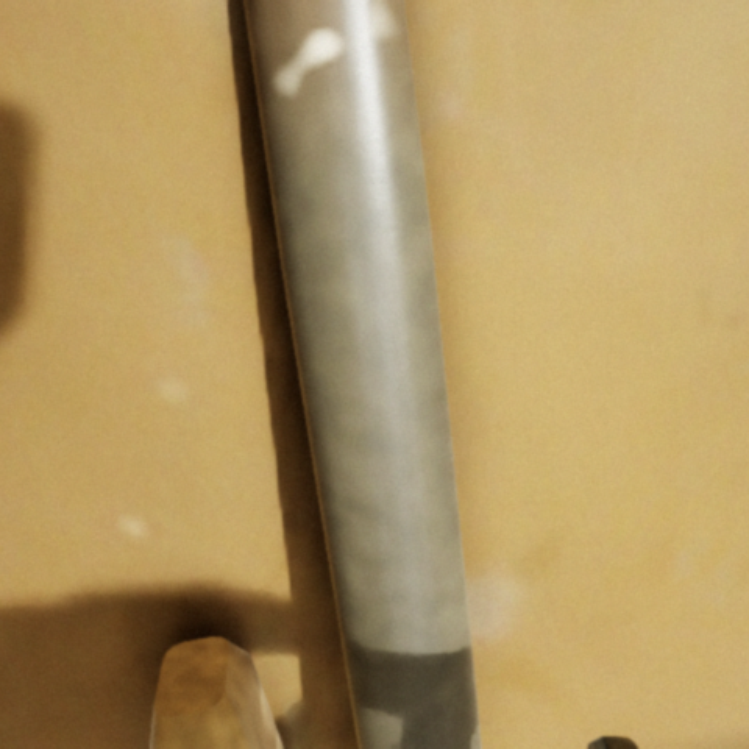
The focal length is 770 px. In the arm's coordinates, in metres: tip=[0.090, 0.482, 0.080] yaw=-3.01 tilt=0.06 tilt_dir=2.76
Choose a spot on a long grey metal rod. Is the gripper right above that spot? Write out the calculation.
Long grey metal rod: at (308, 64)
Going straight down, the gripper lands at: (435, 665)
Offset right in the image: about -0.011 m
Offset up in the image: about 0.081 m
Image right, in the arm's axes = (cos(yaw), sin(yaw)) = (cos(-3.01), sin(-3.01)) = (-0.991, -0.131)
Image up, in the arm's axes = (-sin(yaw), cos(yaw)) = (0.131, -0.991)
Move = offset right * image right + offset up * image up = -0.011 * (-0.991, -0.131) + 0.081 * (0.131, -0.991) = (0.022, -0.079) m
Target = tip + move = (0.090, 0.482) + (0.022, -0.079) = (0.112, 0.403) m
Distance to move = sqrt(0.022^2 + (-0.079)^2) = 0.082 m
Lined up (within 0.02 m)? 0.082 >= 0.02, so no
